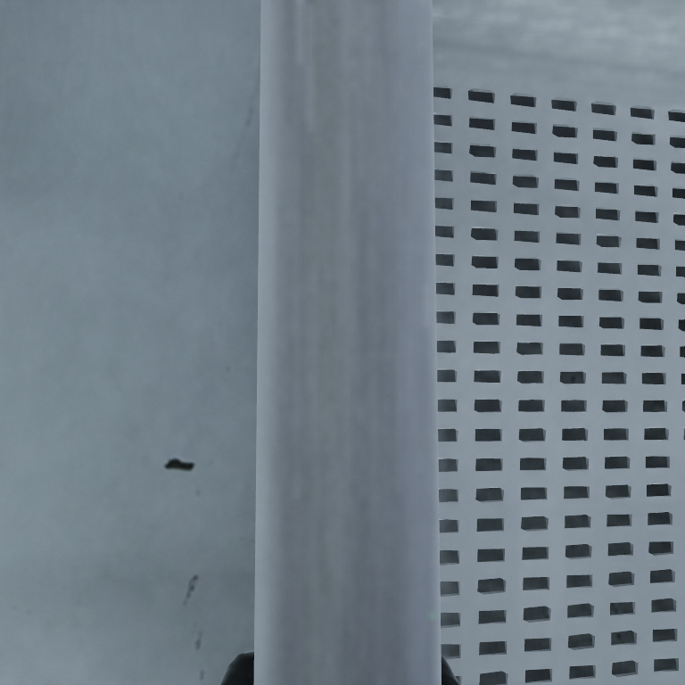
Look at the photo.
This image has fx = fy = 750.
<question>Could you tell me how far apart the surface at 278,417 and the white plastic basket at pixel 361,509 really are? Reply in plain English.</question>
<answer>That's roughly 1.2 centimetres.</answer>
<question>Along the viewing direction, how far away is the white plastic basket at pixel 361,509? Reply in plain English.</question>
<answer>Approximately 6.5 centimetres.</answer>
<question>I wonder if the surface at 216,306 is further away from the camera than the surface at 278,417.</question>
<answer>yes</answer>
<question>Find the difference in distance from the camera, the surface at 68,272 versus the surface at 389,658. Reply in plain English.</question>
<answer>12.1 centimetres farther.</answer>
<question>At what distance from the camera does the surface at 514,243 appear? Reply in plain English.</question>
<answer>18.7 centimetres.</answer>
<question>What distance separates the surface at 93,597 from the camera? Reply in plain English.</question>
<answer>It's about 18.7 centimetres away.</answer>
